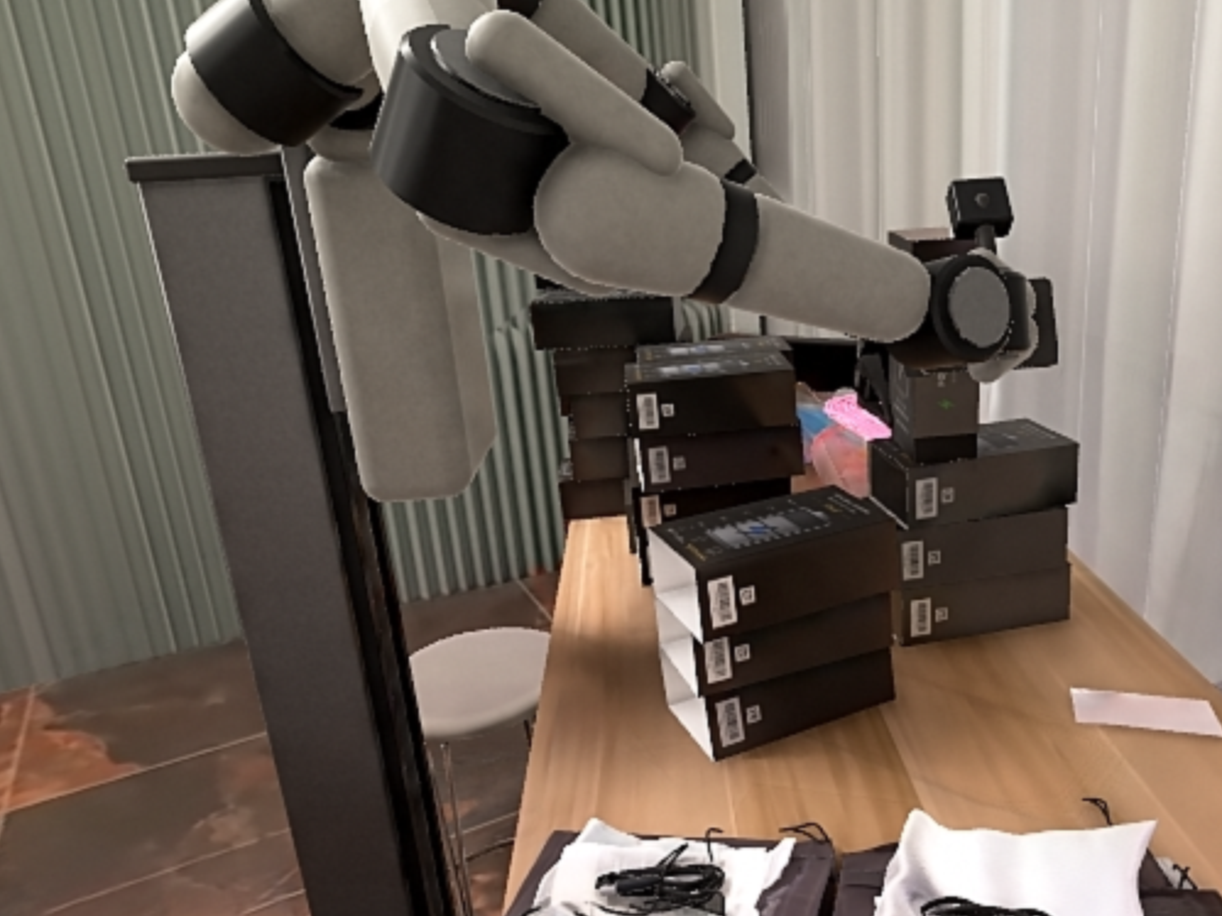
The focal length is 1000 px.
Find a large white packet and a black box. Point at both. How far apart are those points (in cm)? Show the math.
Large white packet: pixel (1064, 875), depth ~ 60.2 cm
Black box: pixel (953, 451), depth ~ 93.6 cm
Difference in the image plane ~ 25.5 cm
Depth difference = 93.6 - 60.2 = 33.4 cm
Straight-line distance = sqrt(difference in the image plane**2 + depth difference**2) = sqrt(25.5**2 + 33.4**2) = 42.0 cm
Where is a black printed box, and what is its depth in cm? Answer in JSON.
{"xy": [944, 412], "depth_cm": 92.3}
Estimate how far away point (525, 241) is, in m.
0.499
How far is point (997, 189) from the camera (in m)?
0.742
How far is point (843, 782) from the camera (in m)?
0.788
